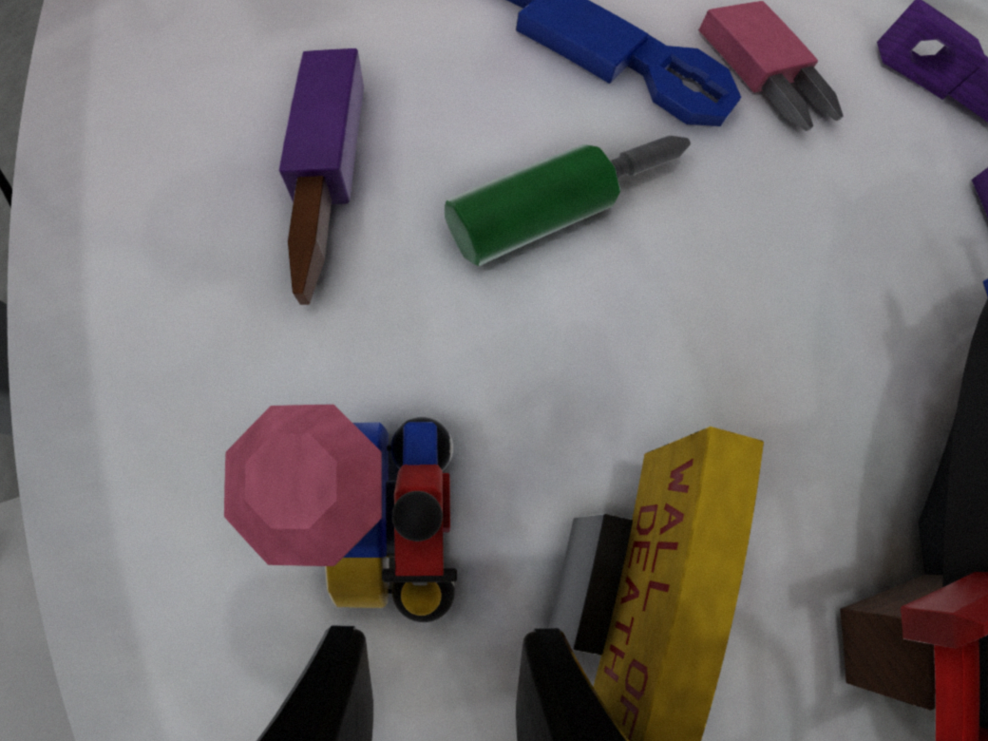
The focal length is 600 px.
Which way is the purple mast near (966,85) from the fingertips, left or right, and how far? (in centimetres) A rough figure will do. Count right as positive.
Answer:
21
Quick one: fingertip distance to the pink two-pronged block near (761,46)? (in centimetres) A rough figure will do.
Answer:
21
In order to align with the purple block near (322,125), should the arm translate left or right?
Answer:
left
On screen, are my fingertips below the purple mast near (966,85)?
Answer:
yes
